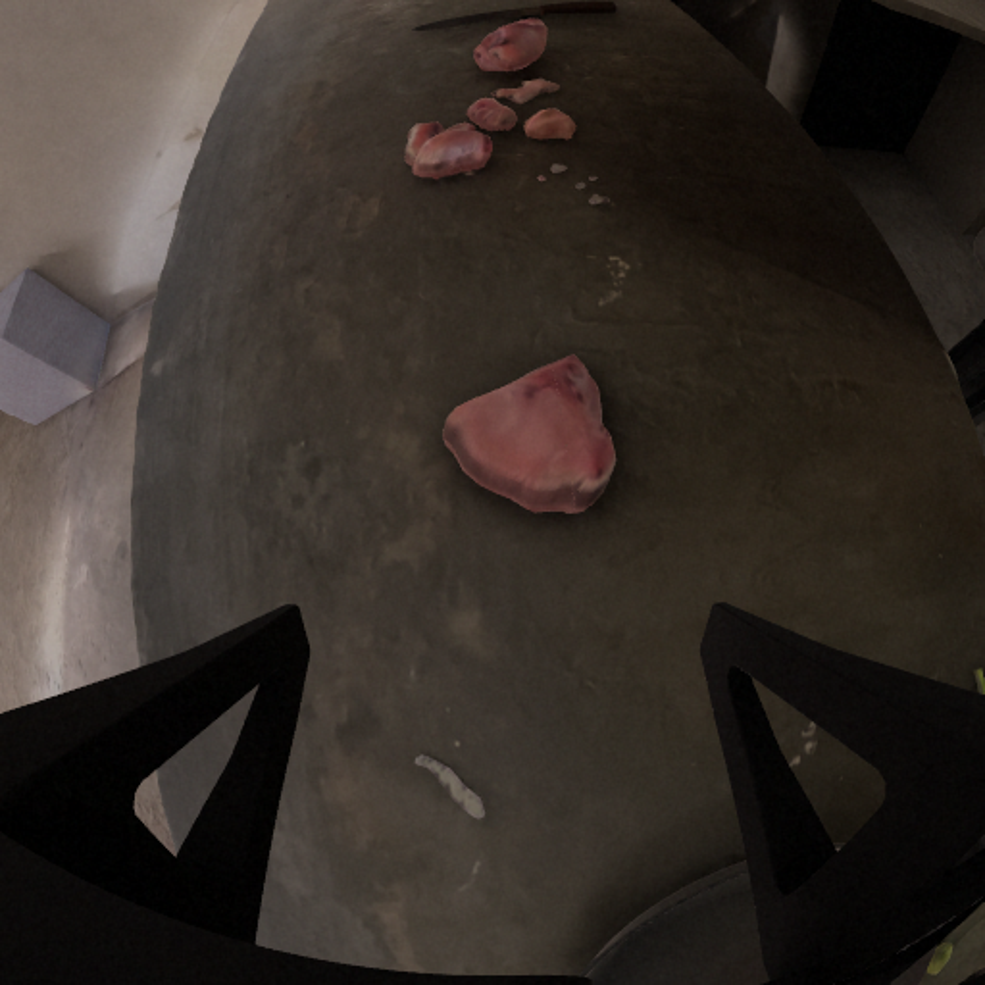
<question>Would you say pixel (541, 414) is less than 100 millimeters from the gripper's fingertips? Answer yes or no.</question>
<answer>No</answer>
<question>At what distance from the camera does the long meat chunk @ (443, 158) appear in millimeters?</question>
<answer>354</answer>
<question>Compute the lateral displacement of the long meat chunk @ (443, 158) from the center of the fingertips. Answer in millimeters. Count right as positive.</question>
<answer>-45</answer>
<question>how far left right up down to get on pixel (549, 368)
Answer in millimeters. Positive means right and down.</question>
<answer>29, -20</answer>
